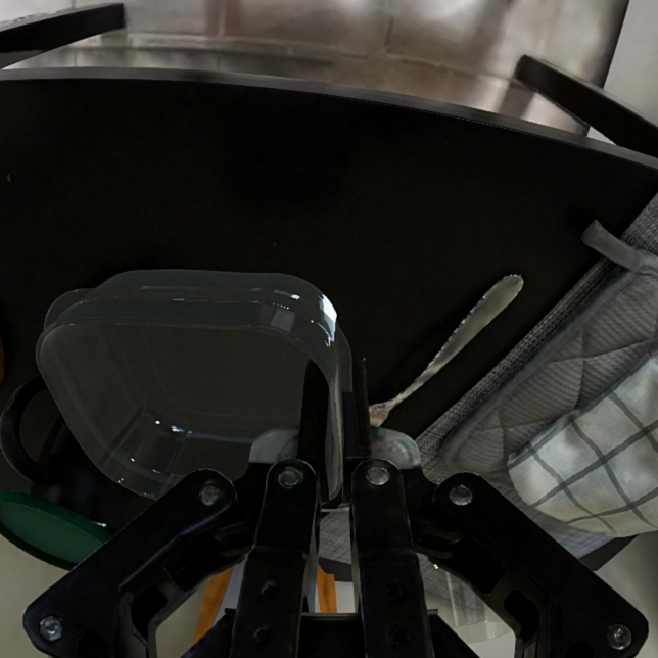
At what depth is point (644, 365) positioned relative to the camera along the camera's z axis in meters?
0.25

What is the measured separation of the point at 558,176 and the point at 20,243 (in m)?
0.29

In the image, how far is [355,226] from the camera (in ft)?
0.77

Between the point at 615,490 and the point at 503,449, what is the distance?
0.282 ft

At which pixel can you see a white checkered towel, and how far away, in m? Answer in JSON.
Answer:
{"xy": [645, 429], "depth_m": 0.262}

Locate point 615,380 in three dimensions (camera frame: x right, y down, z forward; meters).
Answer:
(0.177, 0.035, 0.271)

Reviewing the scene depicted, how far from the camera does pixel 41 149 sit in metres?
0.21

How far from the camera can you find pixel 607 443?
0.923 feet

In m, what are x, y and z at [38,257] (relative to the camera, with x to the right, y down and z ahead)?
(-0.167, -0.038, 0.249)

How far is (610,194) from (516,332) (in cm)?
9.7

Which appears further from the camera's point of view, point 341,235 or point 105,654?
point 341,235

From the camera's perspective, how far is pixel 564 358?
270 mm

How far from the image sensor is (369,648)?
7.4 cm

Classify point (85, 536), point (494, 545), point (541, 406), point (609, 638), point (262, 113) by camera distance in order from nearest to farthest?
1. point (609, 638)
2. point (494, 545)
3. point (262, 113)
4. point (85, 536)
5. point (541, 406)

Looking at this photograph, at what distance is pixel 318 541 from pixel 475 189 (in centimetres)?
17.2

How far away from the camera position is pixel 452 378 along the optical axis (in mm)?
299

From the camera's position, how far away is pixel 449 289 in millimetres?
256

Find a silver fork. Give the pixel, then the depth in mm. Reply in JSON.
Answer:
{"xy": [495, 304], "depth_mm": 255}

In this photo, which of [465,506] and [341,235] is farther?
[341,235]

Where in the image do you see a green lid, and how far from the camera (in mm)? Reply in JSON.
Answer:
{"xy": [35, 533], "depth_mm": 238}
